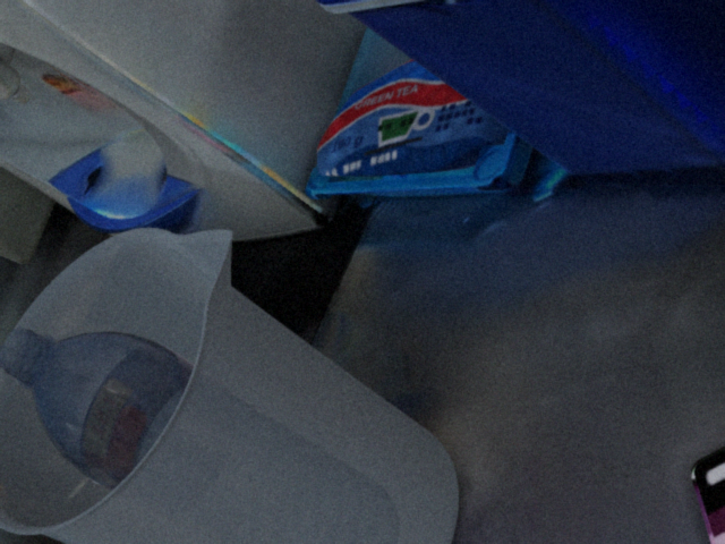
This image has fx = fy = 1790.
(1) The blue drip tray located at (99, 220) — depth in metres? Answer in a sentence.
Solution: I'd estimate 1.48 metres.
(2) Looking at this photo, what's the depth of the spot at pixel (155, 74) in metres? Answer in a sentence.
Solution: It's roughly 1.29 metres from the lens.
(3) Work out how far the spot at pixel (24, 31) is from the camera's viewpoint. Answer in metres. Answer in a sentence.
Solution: The camera is 1.24 metres from the spot at pixel (24, 31).
